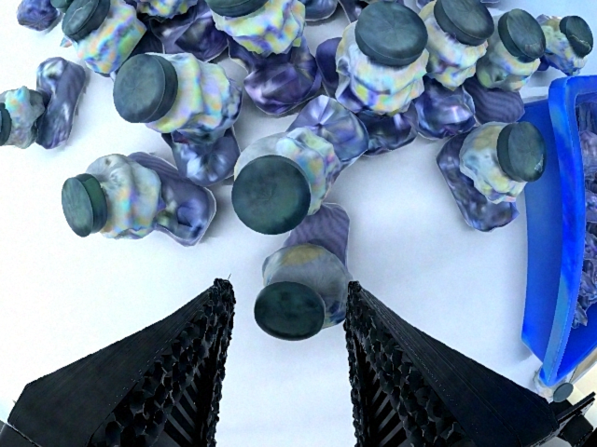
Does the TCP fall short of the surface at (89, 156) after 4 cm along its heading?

Yep

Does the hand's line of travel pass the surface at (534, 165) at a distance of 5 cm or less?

Nope

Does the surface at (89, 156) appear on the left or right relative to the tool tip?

Left

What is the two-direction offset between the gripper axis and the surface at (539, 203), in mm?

Right 178 mm and up 17 mm

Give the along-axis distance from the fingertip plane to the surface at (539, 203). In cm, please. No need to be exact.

Approximately 6 cm

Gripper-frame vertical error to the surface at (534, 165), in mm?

Up 52 mm

